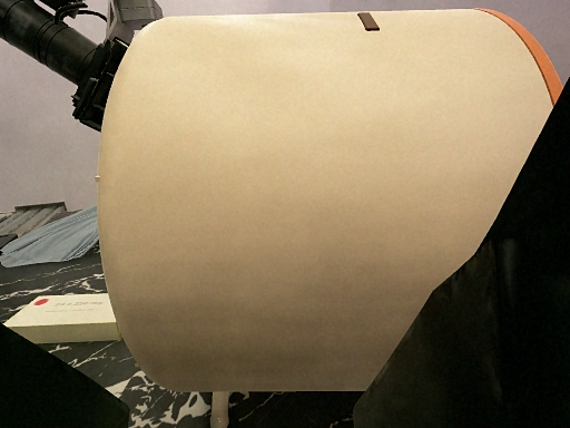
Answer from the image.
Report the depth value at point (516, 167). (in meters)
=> 0.101m
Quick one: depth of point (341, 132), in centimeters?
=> 10.4cm
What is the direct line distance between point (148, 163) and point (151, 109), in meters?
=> 0.021m
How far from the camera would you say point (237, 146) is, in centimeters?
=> 10.3cm
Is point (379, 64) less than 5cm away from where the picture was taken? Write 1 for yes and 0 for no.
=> 0
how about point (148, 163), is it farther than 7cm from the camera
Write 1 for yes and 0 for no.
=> 1
